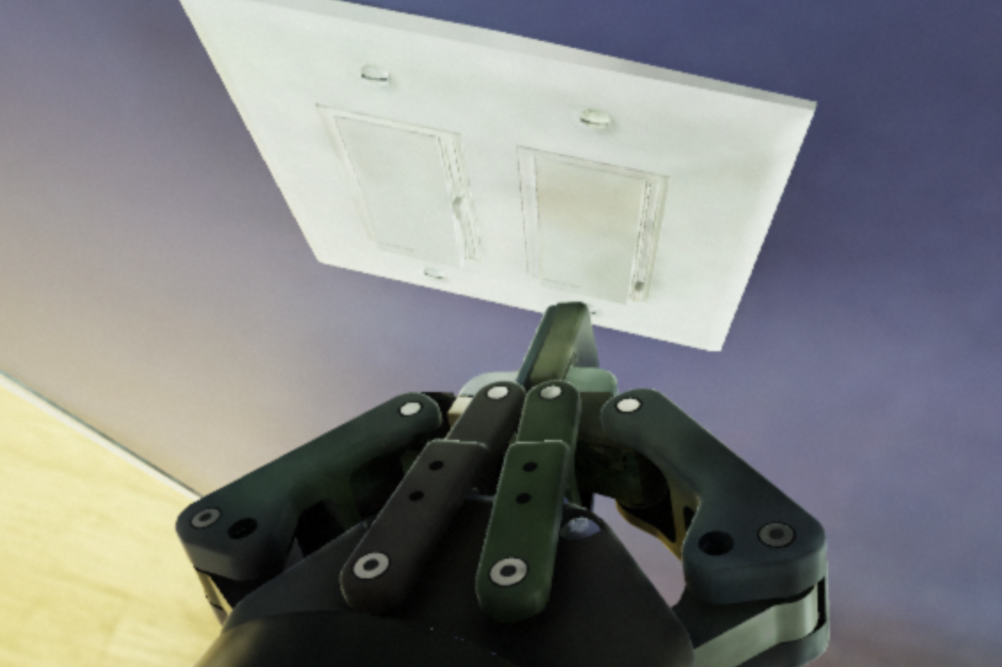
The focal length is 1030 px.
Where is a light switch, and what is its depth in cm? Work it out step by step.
Pixel: (688, 243)
Opposite edges: (237, 109), (767, 227)
Size in pixels = sqrt((767 - 237)**2 + (227 - 109)**2) = 543 px
Actual size ~ 12.4 cm
Depth = focal length * actual size / size in pixels = 1030 * 12.4 / 543 = 23.5 cm
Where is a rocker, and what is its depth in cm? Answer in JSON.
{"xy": [410, 194], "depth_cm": 25.3}
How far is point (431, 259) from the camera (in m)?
0.280
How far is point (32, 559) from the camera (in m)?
1.441
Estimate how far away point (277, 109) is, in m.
0.233
